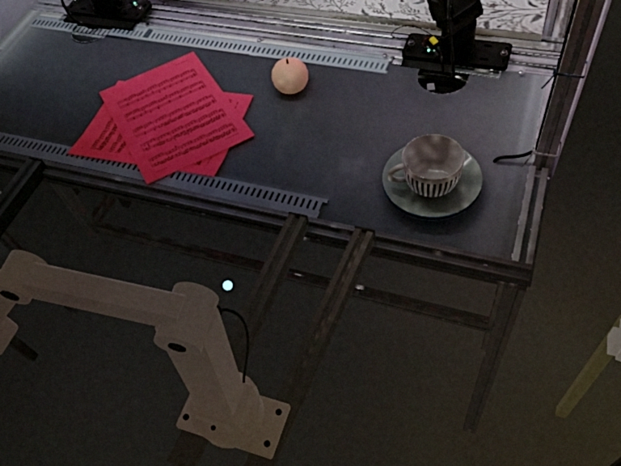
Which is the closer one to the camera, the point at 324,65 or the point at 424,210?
the point at 424,210

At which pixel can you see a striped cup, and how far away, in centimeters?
[424,170], 95.7 centimeters

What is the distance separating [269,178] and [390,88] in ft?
0.97

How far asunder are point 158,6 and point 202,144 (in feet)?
1.58

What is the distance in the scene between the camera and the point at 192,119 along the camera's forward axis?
1.11 meters

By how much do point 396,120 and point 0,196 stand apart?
0.71m

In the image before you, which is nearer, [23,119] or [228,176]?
[228,176]

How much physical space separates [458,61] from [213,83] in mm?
475

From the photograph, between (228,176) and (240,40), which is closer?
(228,176)

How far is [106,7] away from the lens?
1.32 meters

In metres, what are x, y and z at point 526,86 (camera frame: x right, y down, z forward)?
(0.392, -0.265, 1.065)

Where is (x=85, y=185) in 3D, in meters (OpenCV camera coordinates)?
(-0.407, -0.085, 1.061)

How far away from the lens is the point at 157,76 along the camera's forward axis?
1.20 m

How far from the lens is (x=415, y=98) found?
1.08 metres

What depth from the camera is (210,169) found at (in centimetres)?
103.4

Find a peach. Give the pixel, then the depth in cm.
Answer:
(286,74), 108.2 cm

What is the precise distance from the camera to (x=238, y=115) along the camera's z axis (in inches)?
43.59

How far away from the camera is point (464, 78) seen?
1132mm

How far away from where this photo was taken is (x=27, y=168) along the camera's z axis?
106.0 centimetres
